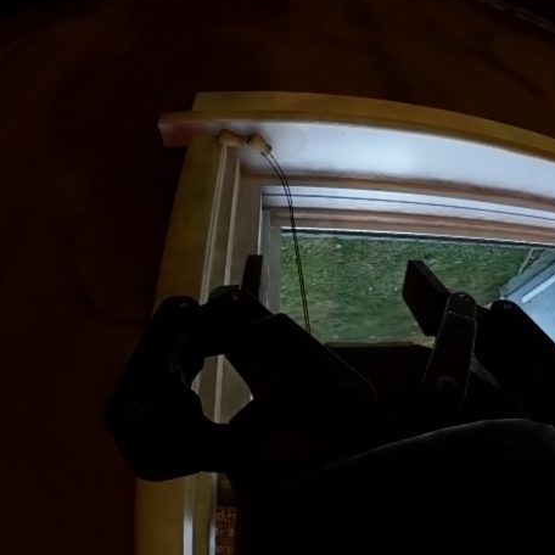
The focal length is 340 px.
distance camera to the spot at pixel column 470, row 9 ... 684 mm
nearer the camera, the spot at pixel column 262, row 59 or the spot at pixel column 365, row 387 ... the spot at pixel column 365, row 387
depth reading for the spot at pixel column 543, row 162 ... 350 mm
the spot at pixel column 397, row 94 camera depth ... 431 mm
farther from viewpoint the spot at pixel column 532, row 360 vs the spot at pixel column 486, row 133 ... the spot at pixel column 486, row 133
Euclidean distance the spot at pixel column 470, row 9 to the spot at pixel column 397, row 94 ... 738 mm
